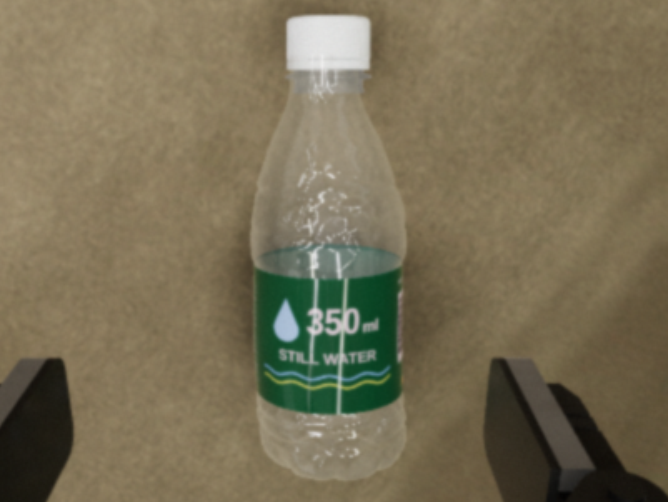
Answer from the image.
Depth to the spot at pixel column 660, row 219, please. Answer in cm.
33.8 centimetres

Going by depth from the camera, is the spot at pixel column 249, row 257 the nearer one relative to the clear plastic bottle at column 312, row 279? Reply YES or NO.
NO

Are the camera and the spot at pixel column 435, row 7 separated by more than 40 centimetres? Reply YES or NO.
NO

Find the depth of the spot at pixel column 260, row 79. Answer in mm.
296 millimetres

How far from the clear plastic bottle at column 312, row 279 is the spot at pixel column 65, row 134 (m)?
0.118 metres

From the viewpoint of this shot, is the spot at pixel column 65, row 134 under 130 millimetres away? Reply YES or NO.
NO

